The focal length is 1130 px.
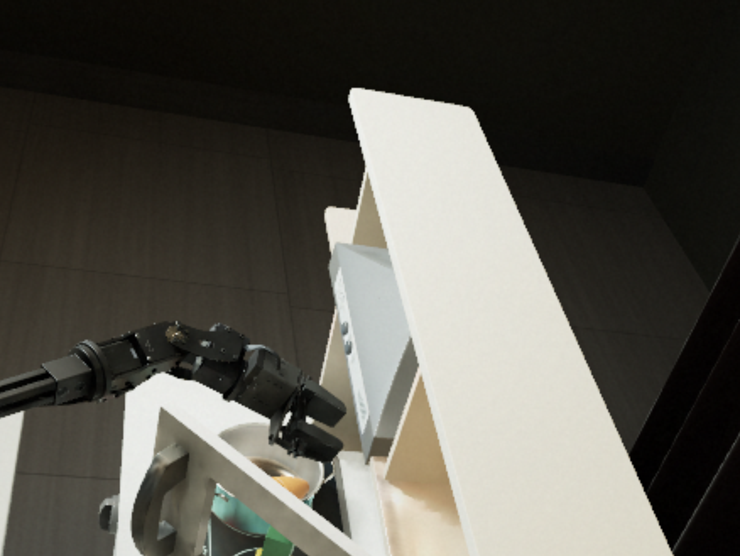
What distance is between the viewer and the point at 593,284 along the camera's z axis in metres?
2.833

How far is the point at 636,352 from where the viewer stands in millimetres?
2622

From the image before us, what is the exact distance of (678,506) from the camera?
1981mm

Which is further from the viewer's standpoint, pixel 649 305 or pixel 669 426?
pixel 649 305

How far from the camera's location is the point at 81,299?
7.520 ft

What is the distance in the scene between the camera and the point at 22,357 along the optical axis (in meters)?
2.110

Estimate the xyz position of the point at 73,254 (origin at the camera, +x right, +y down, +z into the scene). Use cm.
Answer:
(-62.6, -4.9, 241.3)

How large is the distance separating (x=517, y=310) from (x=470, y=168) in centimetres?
21.7

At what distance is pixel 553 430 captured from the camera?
0.736 metres

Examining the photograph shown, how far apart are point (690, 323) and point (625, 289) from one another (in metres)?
0.181

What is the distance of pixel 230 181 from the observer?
2.820 meters

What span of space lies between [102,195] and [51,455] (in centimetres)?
86.3

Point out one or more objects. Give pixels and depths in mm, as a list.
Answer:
- microwave door (271, 543): 682 mm

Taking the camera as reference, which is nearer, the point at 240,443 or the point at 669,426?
the point at 240,443

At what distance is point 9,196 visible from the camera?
2.533 m

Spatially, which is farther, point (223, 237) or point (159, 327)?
point (223, 237)

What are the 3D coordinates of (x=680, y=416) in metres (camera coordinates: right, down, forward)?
(0.554, 0.247, 1.990)

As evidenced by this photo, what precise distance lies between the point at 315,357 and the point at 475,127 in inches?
50.21
